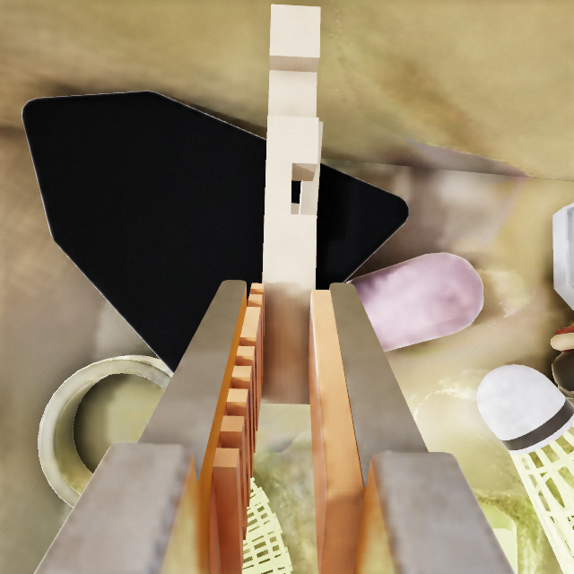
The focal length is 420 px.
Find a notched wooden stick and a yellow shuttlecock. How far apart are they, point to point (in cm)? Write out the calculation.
Notched wooden stick: pixel (301, 41), depth ≈ 7.7 cm
Yellow shuttlecock: pixel (261, 530), depth ≈ 14.5 cm
Gap across the image ≈ 13.1 cm
Depth gap = 14.5 - 7.7 = 6.8 cm
Straight-line distance = √(gap across the image² + depth gap²) = √(13.1² + 6.8²) = 14.8 cm
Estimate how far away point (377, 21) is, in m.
0.09
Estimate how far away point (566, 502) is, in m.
0.15
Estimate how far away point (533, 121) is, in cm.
12.5
